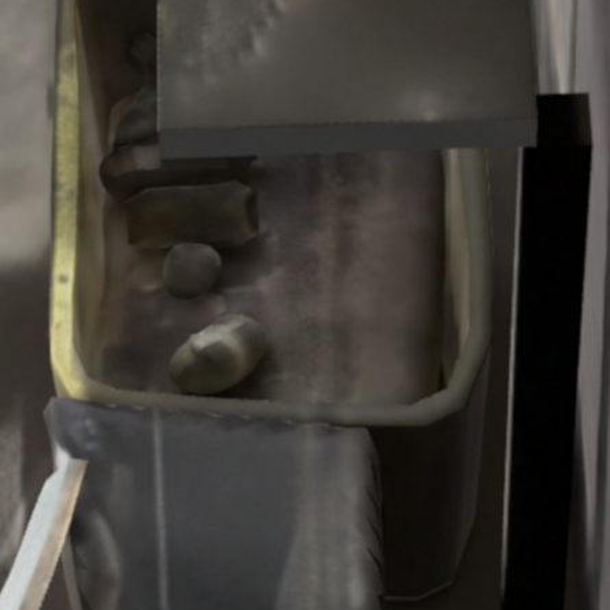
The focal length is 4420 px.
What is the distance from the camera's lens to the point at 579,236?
130.22 inches

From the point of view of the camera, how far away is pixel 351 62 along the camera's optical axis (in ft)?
10.574

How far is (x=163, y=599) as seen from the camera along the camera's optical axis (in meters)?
3.675

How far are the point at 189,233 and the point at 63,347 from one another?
25.3 centimetres

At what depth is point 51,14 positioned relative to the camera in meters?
4.463

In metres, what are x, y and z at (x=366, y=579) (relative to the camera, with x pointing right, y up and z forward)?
(0.051, -0.228, 3.681)

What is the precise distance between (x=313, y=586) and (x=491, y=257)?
38.1cm

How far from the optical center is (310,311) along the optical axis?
3.997 meters

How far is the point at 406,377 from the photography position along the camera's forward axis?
12.882 ft

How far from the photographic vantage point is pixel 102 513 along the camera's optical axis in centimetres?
372.7

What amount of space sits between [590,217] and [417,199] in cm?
55.1

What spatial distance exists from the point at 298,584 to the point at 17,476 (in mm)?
535

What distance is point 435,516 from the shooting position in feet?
12.883

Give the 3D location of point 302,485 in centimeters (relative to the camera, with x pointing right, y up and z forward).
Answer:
(-0.2, -15.3, 373.6)
